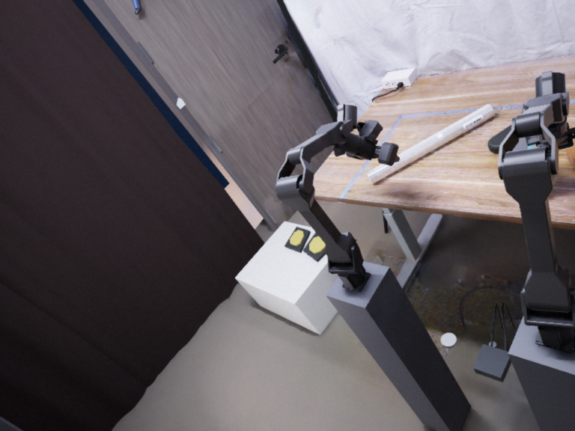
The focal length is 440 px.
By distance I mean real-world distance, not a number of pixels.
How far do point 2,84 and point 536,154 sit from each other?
2191 mm

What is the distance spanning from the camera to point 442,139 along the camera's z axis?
143.8 centimetres

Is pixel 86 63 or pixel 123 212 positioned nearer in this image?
pixel 86 63

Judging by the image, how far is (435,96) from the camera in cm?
169.9

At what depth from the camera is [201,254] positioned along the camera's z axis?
8.973 feet

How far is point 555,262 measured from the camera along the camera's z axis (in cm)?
76.7

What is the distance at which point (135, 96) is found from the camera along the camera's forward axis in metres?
2.350

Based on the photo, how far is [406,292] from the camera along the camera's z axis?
220.6 cm

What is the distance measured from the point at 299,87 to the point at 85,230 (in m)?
1.674

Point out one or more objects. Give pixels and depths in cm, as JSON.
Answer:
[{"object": "white power socket box", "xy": [392, 82], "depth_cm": 189.9}]

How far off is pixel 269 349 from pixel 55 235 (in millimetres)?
1268

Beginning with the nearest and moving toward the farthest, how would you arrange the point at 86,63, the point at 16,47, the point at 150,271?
the point at 16,47 < the point at 86,63 < the point at 150,271

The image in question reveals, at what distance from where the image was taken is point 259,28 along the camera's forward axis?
2.786m

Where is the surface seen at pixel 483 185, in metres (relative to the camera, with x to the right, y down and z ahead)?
(0.556, -0.084, 1.240)

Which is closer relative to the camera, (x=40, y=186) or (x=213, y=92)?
(x=40, y=186)

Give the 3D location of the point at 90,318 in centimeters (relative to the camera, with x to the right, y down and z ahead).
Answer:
(-107.9, 56.5, 239.9)

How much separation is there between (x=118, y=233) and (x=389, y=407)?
164.1 cm

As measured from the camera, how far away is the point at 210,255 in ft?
9.135
